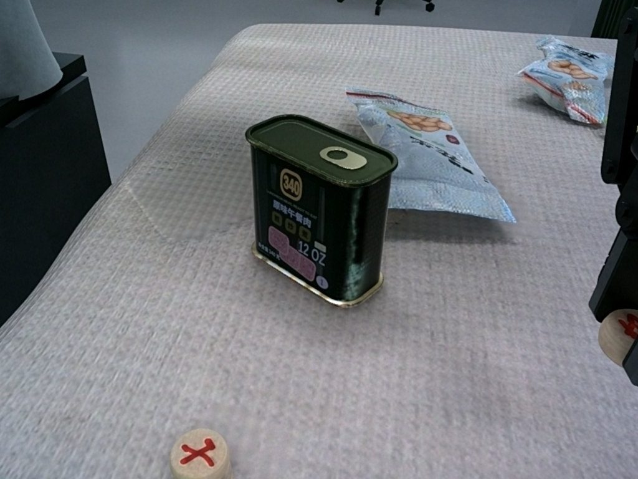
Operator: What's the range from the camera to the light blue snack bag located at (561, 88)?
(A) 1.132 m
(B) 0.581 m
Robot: (B)
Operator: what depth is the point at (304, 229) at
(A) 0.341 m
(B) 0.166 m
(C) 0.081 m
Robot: (A)
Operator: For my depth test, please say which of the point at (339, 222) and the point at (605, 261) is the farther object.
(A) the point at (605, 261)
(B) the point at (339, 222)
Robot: (B)
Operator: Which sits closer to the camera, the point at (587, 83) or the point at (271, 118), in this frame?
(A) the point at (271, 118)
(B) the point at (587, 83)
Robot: (A)
